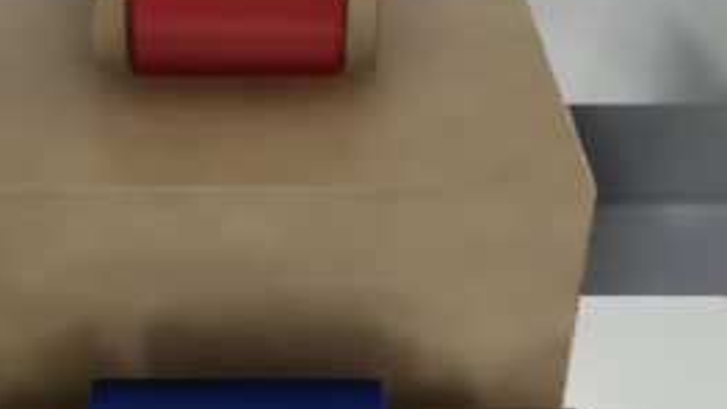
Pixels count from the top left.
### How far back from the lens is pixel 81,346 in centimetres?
11.8 centimeters

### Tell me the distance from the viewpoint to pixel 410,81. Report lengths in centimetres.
12.5 centimeters

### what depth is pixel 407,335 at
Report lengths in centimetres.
11.9 centimeters

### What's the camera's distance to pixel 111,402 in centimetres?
11.7 centimeters

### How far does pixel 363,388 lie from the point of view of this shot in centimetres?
12.0 centimeters

